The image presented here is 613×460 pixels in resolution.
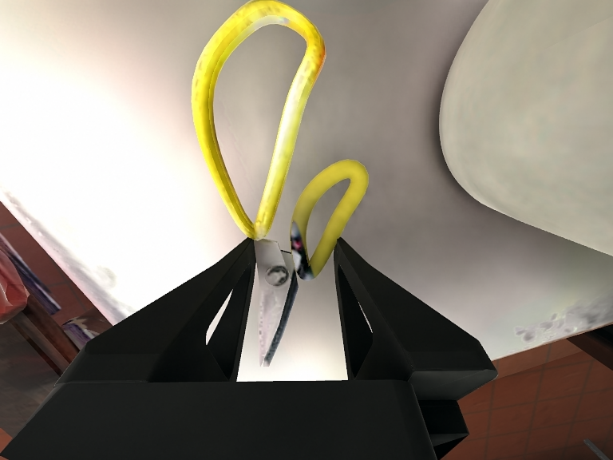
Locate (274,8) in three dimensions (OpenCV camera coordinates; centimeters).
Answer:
(-1.2, -8.4, 8.2)

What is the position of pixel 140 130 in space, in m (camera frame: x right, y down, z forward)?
(-0.107, -0.064, 0.137)

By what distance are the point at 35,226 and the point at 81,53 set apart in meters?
0.123

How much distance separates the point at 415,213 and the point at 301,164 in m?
0.093

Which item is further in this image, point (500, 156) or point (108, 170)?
point (108, 170)

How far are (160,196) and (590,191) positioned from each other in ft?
0.696

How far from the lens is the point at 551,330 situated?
20.5 cm

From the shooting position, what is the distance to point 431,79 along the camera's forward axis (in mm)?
134

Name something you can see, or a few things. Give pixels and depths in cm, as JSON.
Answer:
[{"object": "yellow handled scissors", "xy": [279, 291], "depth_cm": 12.4}]

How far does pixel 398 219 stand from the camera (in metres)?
0.163

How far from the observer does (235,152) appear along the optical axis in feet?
0.471

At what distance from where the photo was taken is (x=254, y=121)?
0.453ft

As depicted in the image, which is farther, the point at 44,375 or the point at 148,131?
the point at 44,375

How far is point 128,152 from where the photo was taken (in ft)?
0.463

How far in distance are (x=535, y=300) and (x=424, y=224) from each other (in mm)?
137

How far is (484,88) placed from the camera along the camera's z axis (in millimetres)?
95

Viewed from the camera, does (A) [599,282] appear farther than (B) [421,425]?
Yes

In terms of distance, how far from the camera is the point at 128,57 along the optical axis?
12.5 cm
